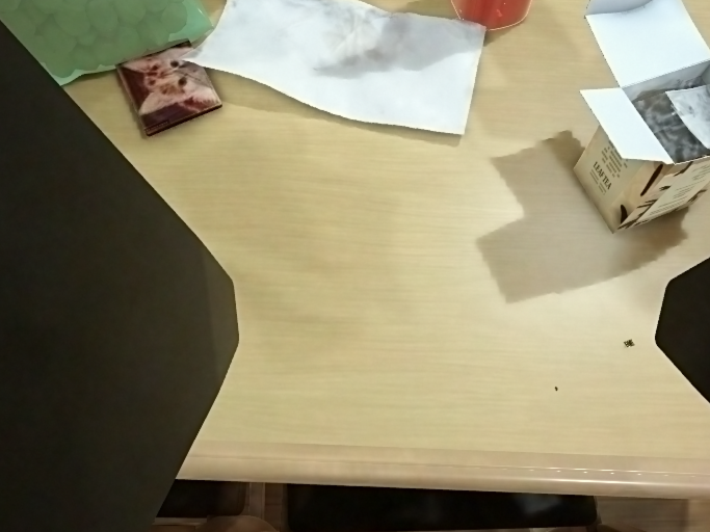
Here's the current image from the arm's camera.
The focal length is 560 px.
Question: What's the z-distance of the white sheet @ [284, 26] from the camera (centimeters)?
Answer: Approximately 56.8 centimeters.

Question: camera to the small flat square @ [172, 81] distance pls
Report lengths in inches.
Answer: Approximately 21.0 inches.

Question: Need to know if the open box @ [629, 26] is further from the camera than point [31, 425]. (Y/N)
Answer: Y.

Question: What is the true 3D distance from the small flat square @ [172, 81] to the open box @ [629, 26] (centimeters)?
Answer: Approximately 39.8 centimeters.

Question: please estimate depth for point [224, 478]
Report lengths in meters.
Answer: Approximately 0.414 meters.

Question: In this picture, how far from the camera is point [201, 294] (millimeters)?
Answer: Approximately 75 millimeters.

